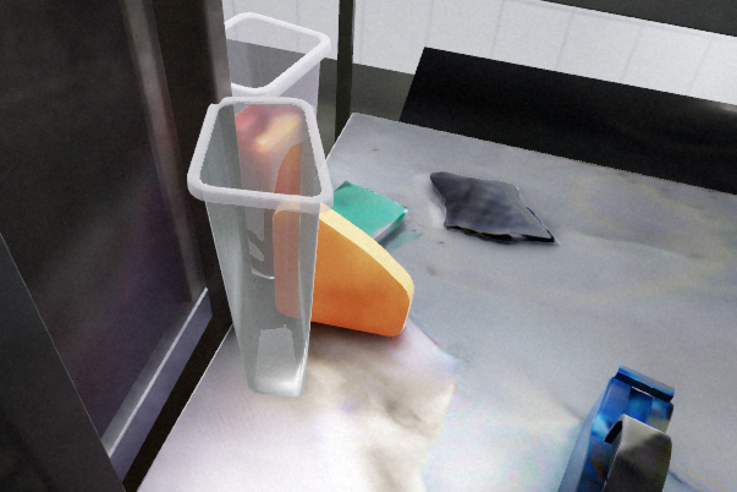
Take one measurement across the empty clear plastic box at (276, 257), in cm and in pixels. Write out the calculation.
True size ≈ 22.8 cm
Opposite edges: (238, 96), (305, 374)
Apparent size = √((305 − 238)² + (374 − 96)²) = 286 px
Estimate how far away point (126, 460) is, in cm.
46.9
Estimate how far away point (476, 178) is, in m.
0.812
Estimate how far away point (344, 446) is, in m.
0.518
